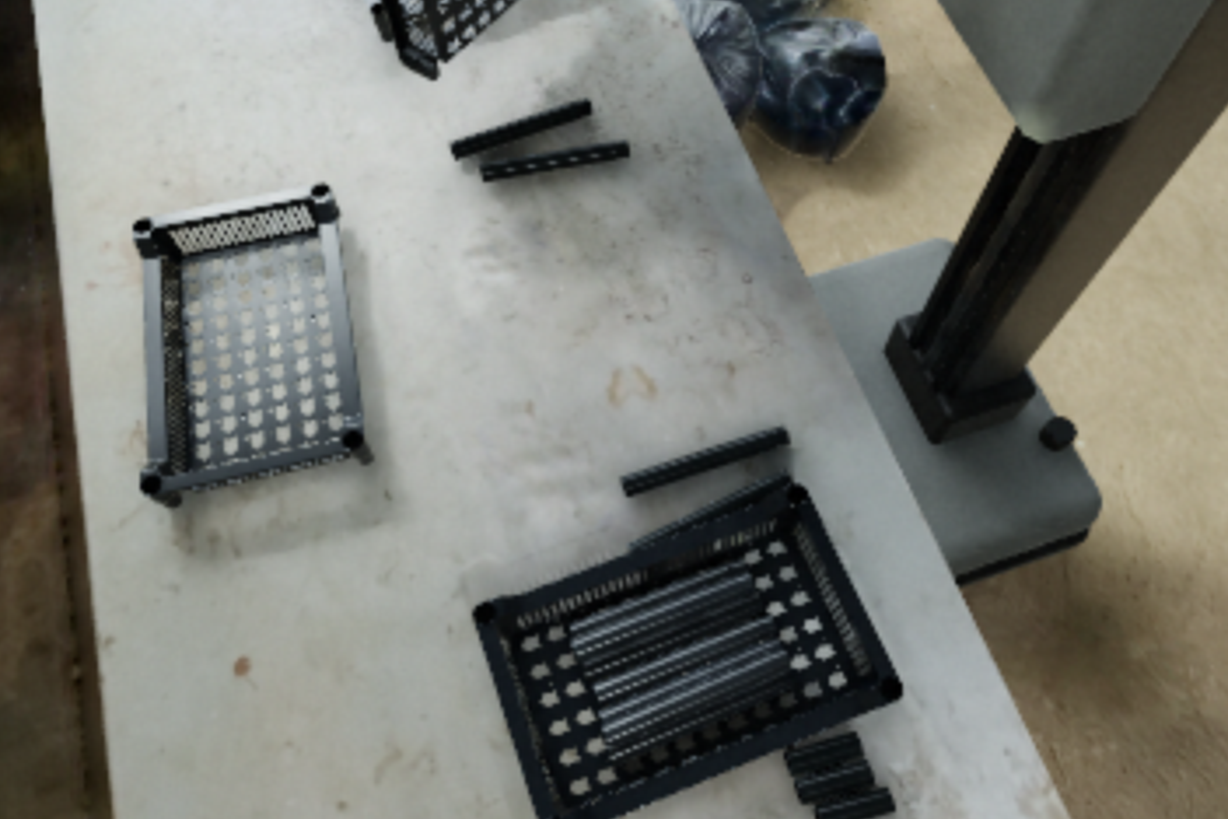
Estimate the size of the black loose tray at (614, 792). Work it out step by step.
Actual size ≈ 25.8 cm
Opposite edges: (507, 729), (853, 582)
Size in the image = √((853 − 507)² + (729 − 582)²) = 376 px
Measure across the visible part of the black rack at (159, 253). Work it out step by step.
Actual size ≈ 16.7 cm
Opposite edges: (143, 359), (352, 332)
Size in the image = √((352 − 143)² + (359 − 332)²) = 211 px
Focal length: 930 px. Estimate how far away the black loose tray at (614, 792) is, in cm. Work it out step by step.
Depth = focal length × actual size ÷ size in the image = 930 × 25.8 ÷ 376 = 63.8 cm
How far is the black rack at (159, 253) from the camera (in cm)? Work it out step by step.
Depth = focal length × actual size ÷ size in the image = 930 × 16.7 ÷ 211 = 73.6 cm
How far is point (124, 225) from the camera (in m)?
0.836
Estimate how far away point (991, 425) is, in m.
1.222
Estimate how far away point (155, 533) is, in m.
0.720
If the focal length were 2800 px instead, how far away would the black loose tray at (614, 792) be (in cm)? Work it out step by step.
Depth = focal length × actual size ÷ size in the image = 2800 × 25.8 ÷ 376 = 192.1 cm
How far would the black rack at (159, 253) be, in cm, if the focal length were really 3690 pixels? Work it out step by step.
Depth = focal length × actual size ÷ size in the image = 3690 × 16.7 ÷ 211 = 292.1 cm
